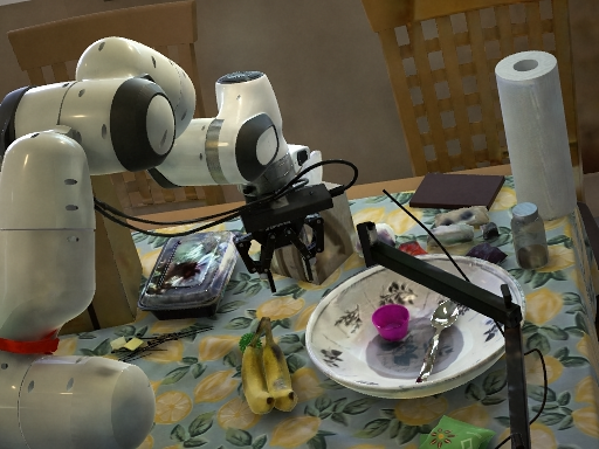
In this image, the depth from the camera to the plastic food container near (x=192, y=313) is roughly 2.5 meters.
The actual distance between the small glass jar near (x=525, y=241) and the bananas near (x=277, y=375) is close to 0.5 meters.
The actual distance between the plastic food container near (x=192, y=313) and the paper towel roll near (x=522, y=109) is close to 0.6 meters.
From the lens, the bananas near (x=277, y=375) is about 2.3 meters away.
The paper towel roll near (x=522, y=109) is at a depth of 2.4 meters.
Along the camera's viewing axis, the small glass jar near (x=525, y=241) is 2.4 meters out.
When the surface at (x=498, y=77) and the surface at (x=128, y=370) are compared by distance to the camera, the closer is the surface at (x=128, y=370).
